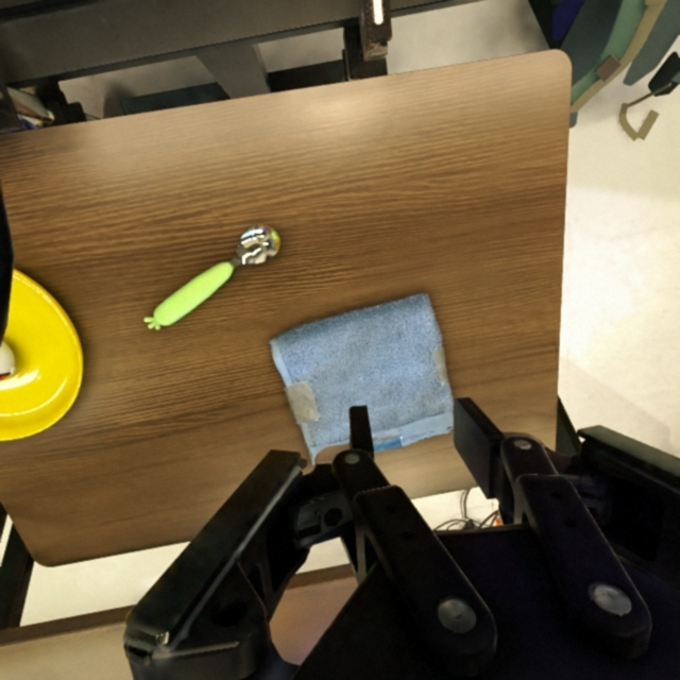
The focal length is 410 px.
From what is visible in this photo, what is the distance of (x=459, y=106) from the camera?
0.356 meters

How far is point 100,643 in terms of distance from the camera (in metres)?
0.359

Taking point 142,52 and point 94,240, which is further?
point 94,240

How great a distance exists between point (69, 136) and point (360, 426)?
14.08 inches

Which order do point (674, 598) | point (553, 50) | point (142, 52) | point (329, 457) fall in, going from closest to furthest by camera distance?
point (674, 598) < point (329, 457) < point (142, 52) < point (553, 50)

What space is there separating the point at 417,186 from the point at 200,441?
1.120ft

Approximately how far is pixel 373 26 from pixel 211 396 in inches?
13.60

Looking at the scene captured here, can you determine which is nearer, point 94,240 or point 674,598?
point 674,598

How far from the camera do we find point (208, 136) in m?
0.347

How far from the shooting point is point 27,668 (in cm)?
36.3

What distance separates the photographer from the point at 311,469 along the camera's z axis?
0.473 metres

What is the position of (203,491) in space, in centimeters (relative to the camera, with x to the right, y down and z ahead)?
(-15.5, 17.2, 47.0)

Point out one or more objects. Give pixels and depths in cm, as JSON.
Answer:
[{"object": "green handled spoon", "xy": [257, 251], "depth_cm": 37.9}]

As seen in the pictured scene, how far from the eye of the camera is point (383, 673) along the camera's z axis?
0.065 m

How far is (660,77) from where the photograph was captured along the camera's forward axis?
2.919 feet

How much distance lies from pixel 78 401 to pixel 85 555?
0.206m

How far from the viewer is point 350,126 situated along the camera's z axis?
1.161ft

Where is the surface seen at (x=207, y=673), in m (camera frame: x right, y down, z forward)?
(-0.022, 0.055, 0.068)
